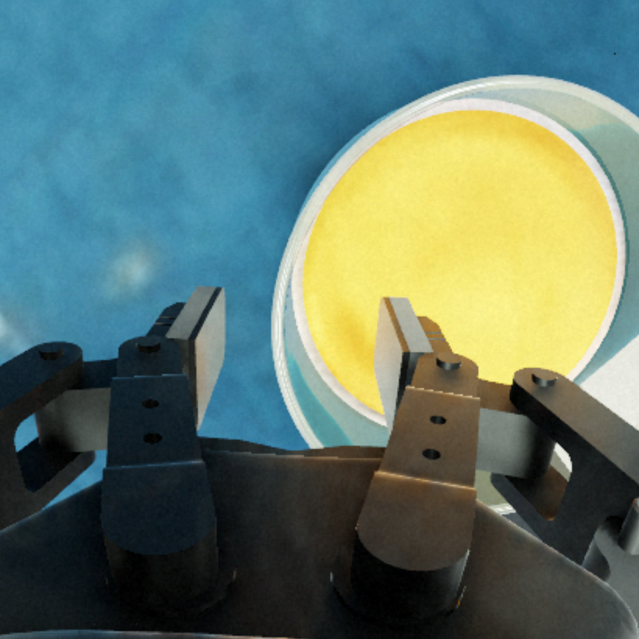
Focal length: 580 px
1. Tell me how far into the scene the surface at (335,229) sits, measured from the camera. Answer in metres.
0.177
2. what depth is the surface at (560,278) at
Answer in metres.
0.188
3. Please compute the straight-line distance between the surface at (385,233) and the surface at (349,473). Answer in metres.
0.111
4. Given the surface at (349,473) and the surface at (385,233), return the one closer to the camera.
surface at (349,473)
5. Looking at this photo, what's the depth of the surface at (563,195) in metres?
0.177
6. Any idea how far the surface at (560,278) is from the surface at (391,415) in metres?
0.098
